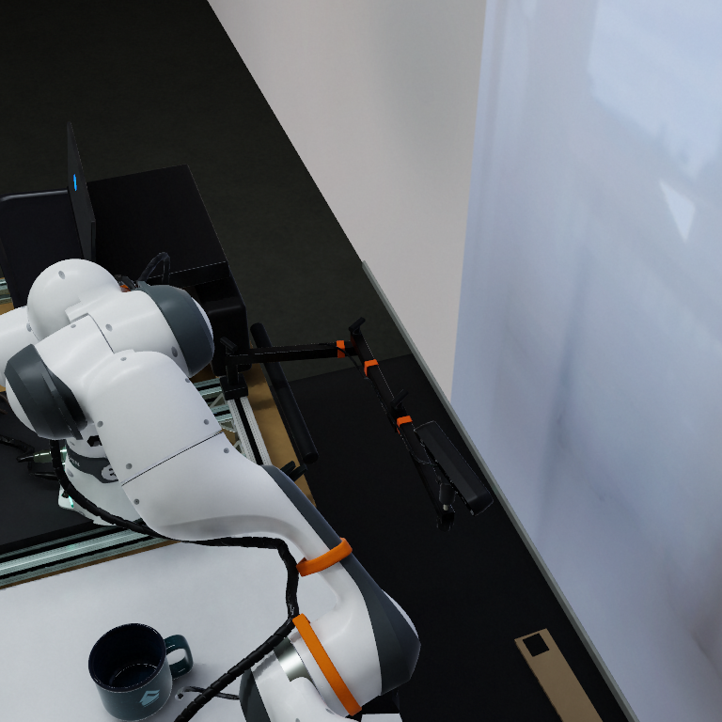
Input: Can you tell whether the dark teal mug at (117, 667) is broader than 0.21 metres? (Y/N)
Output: N
